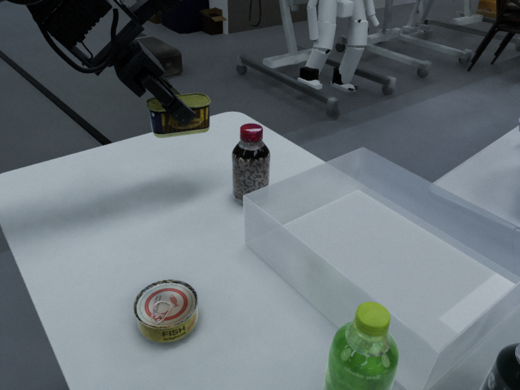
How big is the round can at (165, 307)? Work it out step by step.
True span ~ 8.3 cm
Edge pixels: (165, 279), (165, 342)
Span in the image = 342 - 279 = 63 px
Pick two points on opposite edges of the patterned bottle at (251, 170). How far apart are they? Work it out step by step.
True span ~ 6.3 cm
Edge pixels: (232, 170), (269, 170)
Span in the image = 269 - 232 = 37 px
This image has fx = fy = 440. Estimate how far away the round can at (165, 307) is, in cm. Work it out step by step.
Distance from the camera = focal length * true span / span in the image = 440 * 8.3 / 63 = 58.0 cm
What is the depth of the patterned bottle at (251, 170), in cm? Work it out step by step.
Distance from the camera = focal length * true span / span in the image = 440 * 6.3 / 37 = 74.9 cm
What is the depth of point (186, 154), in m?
0.926
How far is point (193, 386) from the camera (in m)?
0.490
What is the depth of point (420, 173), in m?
2.395
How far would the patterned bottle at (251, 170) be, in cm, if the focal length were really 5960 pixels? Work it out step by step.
Distance from the camera = focal length * true span / span in the image = 5960 * 6.3 / 37 = 1014.8 cm
